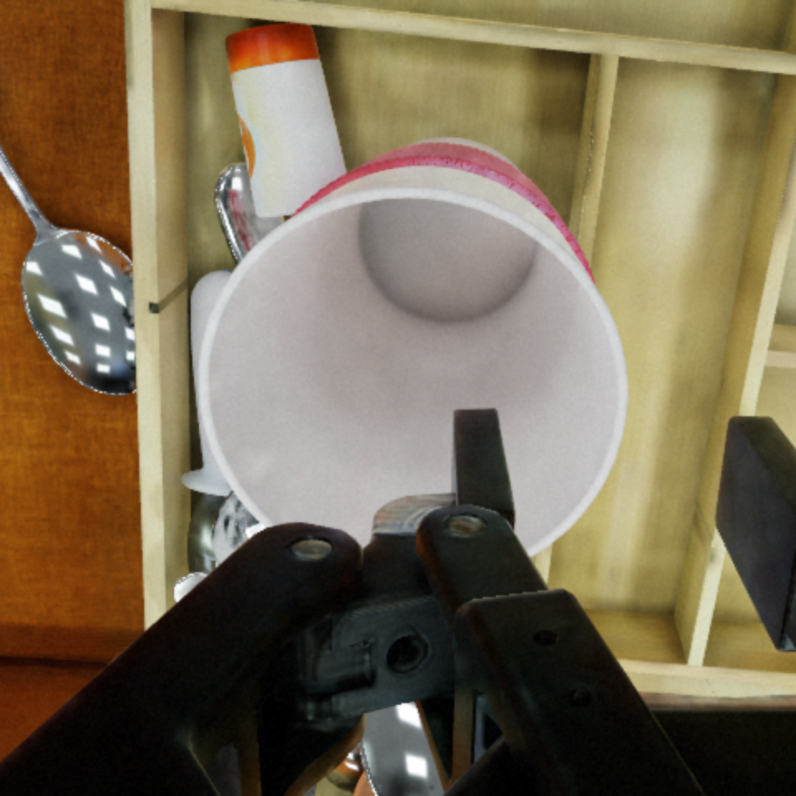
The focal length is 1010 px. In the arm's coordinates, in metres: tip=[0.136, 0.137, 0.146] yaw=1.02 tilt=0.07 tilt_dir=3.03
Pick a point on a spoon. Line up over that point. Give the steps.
Spoon: at (87, 325)
Where the gripper would land: (534, 253)
Offset right in the picture ≈ -0.210 m
Offset up in the picture ≈ -0.065 m
Picture right, in the arm's axes = (cos(yaw), sin(yaw)) = (cos(1.02), sin(1.02)) = (0.523, 0.852)
Picture up, in the arm's axes = (-sin(yaw), cos(yaw)) = (-0.852, 0.523)
Move = offset right * picture right + offset up * picture up = -0.210 * (0.523, 0.852) + (-0.065) * (-0.852, 0.523) = (-0.054, -0.213) m
Target = tip + move = (0.136, 0.137) + (-0.054, -0.213) = (0.082, -0.076) m
Distance to move = sqrt((-0.054)^2 + (-0.213)^2) = 0.220 m
Lined up already (within 0.02 m)? 0.220 >= 0.02, so no
